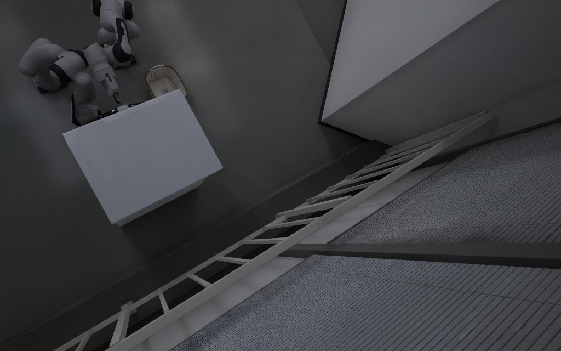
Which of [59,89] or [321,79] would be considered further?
[321,79]

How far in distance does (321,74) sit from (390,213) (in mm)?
1723

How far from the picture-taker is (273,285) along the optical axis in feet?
6.15

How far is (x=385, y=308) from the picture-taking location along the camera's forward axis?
3.531ft

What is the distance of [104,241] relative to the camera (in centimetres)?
242.0

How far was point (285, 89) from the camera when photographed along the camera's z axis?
3.12 meters

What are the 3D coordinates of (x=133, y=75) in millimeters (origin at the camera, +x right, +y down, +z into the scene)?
(-1087, -738, 2680)

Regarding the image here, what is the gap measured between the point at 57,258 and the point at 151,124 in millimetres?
1204

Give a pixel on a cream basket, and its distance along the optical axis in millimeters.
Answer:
[156,89], 2715 millimeters

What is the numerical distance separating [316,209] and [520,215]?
115.3cm

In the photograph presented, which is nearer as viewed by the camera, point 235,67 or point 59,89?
point 59,89

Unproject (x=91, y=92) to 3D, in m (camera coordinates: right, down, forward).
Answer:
(-1.091, -0.480, 2.088)

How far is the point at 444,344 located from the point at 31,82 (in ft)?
9.17

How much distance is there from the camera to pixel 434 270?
115.2 centimetres

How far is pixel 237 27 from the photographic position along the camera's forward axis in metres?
3.06

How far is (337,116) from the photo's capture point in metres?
2.98

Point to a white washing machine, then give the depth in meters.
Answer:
[144,175], 1.769 meters

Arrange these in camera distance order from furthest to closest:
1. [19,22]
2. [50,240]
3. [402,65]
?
[19,22] > [50,240] > [402,65]

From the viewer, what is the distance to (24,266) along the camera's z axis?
2.24 m
